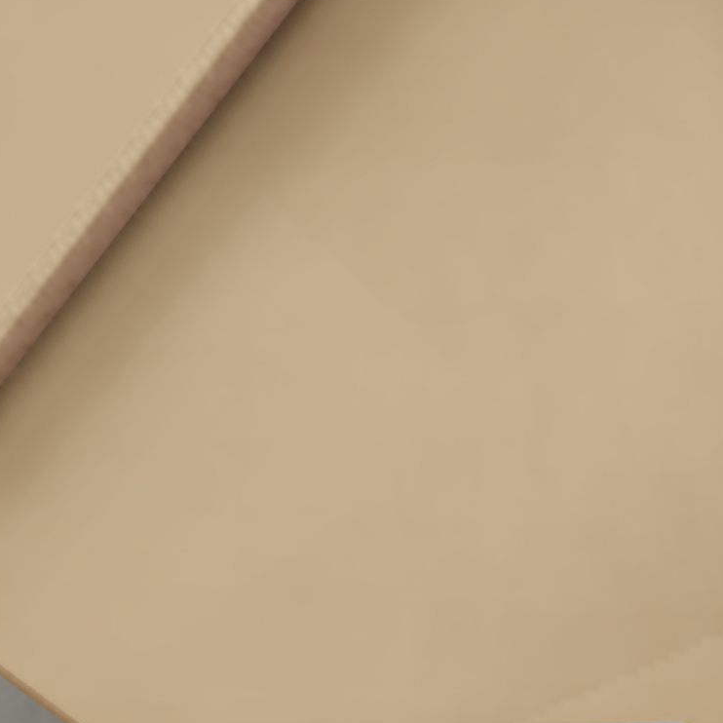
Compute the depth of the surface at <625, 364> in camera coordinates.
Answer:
about 213 millimeters
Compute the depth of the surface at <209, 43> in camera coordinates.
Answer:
about 177 millimeters
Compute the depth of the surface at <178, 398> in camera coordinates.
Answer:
about 215 millimeters
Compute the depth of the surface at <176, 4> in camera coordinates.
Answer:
about 176 millimeters
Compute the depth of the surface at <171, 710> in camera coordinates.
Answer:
about 223 millimeters
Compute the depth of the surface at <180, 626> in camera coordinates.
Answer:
about 220 millimeters
